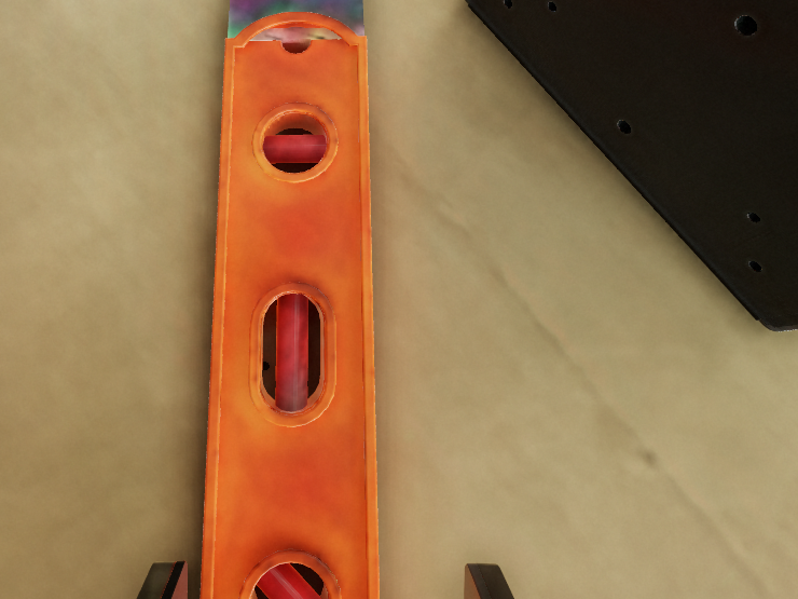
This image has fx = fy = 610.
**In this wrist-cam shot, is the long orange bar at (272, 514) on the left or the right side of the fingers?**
left

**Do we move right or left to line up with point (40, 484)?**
left

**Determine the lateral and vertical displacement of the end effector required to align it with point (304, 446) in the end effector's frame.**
left: 0.5 centimeters / up: 2.5 centimeters

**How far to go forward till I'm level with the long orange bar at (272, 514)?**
1.1 centimeters

